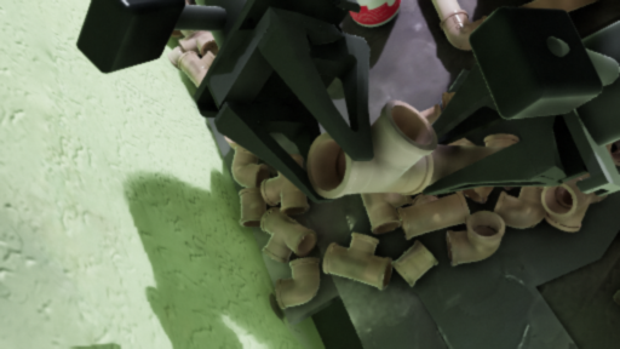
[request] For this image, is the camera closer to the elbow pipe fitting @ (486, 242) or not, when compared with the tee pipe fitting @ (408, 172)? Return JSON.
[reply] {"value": false}
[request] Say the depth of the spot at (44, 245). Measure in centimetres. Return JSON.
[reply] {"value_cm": 34.3}
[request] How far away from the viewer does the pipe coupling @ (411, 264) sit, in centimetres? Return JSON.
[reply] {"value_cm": 55.2}
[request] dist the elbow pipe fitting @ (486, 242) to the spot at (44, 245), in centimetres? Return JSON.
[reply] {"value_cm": 39.1}
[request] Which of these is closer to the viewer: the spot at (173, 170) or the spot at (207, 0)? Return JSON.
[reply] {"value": "spot at (207, 0)"}
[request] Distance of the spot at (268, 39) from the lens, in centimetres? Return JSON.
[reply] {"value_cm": 26.6}
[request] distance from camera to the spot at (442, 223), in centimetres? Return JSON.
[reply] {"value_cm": 54.0}
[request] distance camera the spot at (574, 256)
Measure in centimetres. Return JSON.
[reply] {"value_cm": 53.0}
